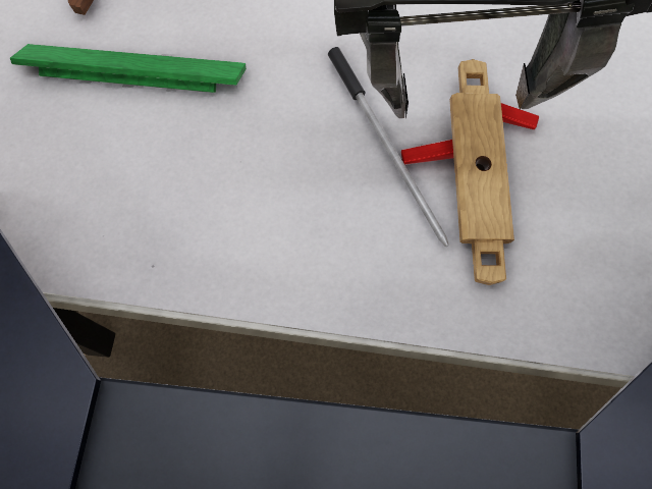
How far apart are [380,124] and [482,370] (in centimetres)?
77.7

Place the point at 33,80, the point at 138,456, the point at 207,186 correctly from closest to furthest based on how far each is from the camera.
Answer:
the point at 138,456, the point at 207,186, the point at 33,80

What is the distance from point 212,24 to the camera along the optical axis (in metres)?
0.499

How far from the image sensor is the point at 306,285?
1.348 feet

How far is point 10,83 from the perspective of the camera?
0.492 meters

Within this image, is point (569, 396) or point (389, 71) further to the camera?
point (569, 396)

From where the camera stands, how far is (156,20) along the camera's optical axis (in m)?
0.504

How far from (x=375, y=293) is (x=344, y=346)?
4.4cm

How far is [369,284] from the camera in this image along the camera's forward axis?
40.8 cm

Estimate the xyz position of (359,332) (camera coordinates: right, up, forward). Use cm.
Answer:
(2.2, -5.9, 39.7)

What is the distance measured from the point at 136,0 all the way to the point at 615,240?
1.424ft

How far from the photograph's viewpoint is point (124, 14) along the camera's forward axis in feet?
1.671

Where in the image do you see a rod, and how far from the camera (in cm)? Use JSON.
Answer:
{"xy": [357, 94], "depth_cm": 45.3}

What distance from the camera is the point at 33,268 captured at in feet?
1.412

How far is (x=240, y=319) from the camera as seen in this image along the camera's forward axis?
0.406 metres

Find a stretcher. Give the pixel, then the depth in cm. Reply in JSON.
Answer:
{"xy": [487, 211], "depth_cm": 40.4}

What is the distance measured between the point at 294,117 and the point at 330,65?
0.055m

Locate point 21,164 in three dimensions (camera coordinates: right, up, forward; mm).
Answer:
(-238, 63, 463)

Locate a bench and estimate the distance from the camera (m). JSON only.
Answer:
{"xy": [50, 55], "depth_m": 0.482}

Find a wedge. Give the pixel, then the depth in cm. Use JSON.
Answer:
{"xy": [417, 154], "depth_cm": 43.4}

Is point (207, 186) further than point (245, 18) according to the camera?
No
